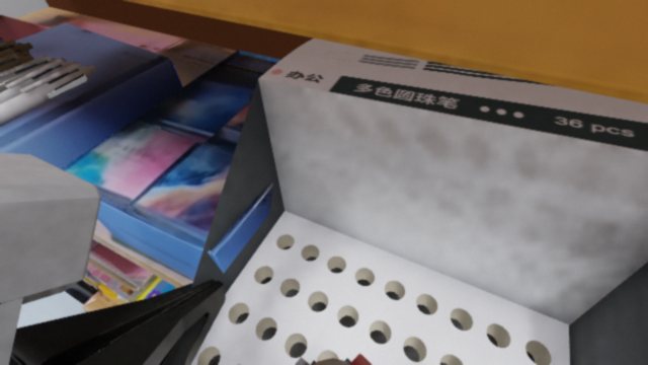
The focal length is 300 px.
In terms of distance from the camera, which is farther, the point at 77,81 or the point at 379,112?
the point at 77,81

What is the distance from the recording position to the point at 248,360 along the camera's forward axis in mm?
156

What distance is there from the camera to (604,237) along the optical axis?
0.125 m

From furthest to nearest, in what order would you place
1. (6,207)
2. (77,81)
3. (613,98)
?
(77,81) > (613,98) > (6,207)

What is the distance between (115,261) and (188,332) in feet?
1.117

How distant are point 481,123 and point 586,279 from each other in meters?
0.094

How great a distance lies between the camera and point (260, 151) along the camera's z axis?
0.170 metres

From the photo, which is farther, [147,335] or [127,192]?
[127,192]

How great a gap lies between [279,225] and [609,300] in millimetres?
178

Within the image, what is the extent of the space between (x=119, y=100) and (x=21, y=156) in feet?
0.650

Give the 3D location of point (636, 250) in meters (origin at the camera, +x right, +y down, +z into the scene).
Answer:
(0.126, 0.028, 0.123)

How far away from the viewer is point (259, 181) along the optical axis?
179 millimetres

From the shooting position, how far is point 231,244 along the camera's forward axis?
0.171 meters

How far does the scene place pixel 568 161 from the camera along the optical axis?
113 mm

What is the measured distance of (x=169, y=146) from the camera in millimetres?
215

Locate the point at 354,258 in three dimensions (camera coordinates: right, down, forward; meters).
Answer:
(0.020, 0.048, 0.192)

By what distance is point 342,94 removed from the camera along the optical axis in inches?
5.27

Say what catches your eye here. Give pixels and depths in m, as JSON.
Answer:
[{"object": "white pen", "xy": [43, 92], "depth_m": 0.215}, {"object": "blue box", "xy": [152, 234], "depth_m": 0.187}]
